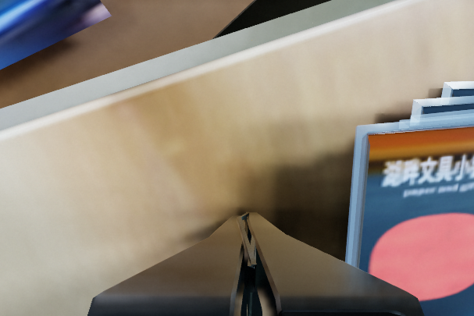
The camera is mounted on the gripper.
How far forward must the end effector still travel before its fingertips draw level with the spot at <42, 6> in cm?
18.9
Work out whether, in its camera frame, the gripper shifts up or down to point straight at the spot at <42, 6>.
up
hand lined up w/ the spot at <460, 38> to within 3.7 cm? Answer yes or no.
No.
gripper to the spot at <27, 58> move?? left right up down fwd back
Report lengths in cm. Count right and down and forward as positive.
(-15.3, -0.4, 23.4)
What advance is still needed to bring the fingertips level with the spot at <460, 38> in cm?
1.3
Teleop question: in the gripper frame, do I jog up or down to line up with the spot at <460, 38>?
up
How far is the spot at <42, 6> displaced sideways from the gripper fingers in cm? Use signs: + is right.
-12.1
